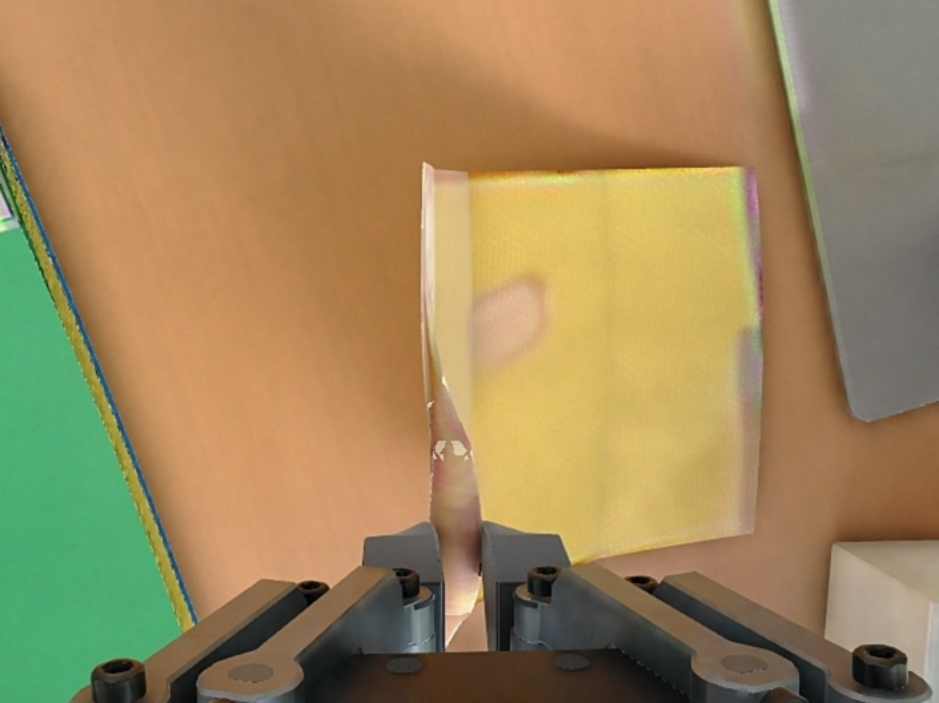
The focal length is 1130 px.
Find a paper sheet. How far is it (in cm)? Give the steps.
Pixel: (649, 402)
Endpoints: (592, 170), (592, 560)
Size in pixels = 560 - 170 = 390 px
Physical size ≈ 14.5 cm
Distance from the camera = focal length × physical size / size in pixels = 1130 × 14.5 / 390 = 42.0 cm
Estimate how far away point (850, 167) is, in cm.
43.3
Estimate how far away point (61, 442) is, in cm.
37.0
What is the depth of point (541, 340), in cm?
38.7
